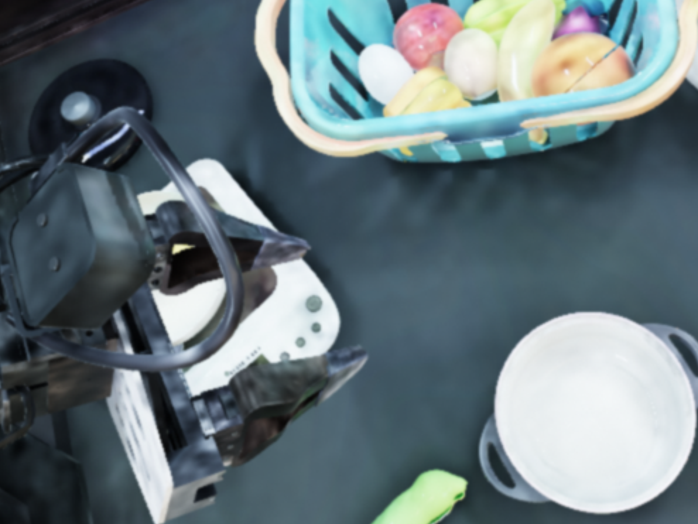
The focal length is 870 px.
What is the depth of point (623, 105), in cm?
50.6
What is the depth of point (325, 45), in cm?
61.4
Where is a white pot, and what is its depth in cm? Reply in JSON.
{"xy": [633, 430], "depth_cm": 55.7}
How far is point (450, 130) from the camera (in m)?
0.531
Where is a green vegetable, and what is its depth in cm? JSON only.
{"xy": [411, 517], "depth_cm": 54.0}
